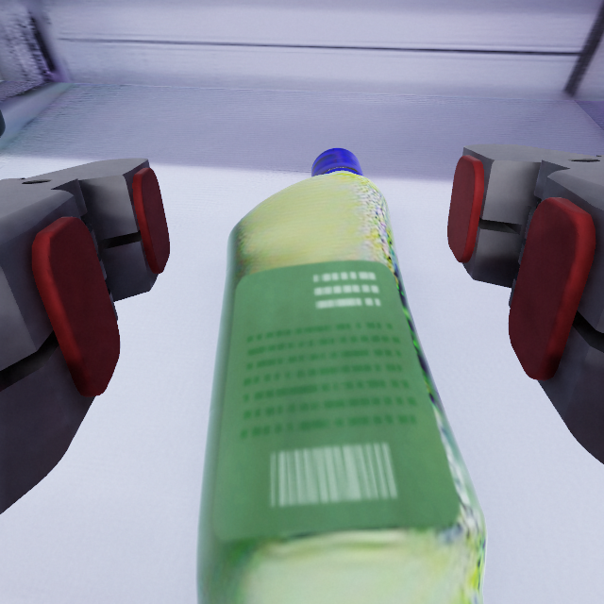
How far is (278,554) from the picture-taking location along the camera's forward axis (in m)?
0.090

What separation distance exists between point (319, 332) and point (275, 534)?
6.1 centimetres

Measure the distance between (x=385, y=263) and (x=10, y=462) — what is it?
0.131 meters

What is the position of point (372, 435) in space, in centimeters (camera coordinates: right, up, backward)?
(1.9, -3.7, -10.6)

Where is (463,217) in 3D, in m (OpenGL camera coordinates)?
(0.049, 0.026, -0.117)

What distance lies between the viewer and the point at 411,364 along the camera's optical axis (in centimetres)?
12.3

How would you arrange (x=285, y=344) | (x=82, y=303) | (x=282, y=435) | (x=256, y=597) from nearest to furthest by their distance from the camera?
(x=82, y=303) → (x=256, y=597) → (x=282, y=435) → (x=285, y=344)

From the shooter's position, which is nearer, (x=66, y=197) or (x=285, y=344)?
(x=66, y=197)

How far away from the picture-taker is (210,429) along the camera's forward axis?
0.121m

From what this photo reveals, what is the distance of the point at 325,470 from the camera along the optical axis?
101mm

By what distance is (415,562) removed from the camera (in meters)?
0.087

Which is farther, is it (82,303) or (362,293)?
(362,293)

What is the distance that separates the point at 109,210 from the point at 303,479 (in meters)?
0.088

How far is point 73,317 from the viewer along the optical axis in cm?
6.2

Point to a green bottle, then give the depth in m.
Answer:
(343, 452), 0.103 m

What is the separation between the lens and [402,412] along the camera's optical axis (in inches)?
4.34

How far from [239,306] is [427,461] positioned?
8.5cm

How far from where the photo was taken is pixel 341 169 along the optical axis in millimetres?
211
